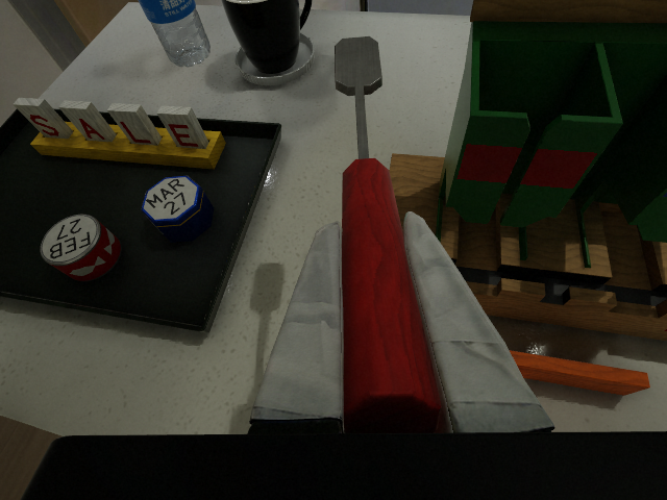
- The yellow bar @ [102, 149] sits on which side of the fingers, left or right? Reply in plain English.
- In the photo, the yellow bar @ [102, 149] is found to the left of the gripper.
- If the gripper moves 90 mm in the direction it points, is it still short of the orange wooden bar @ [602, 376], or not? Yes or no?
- No
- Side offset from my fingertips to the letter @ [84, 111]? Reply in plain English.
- I need to move sideways to line up with the letter @ [84, 111], and the move is 277 mm left.
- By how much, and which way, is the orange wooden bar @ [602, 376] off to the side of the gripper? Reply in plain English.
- For the fingers to line up with the orange wooden bar @ [602, 376], the hand should shift 165 mm right.
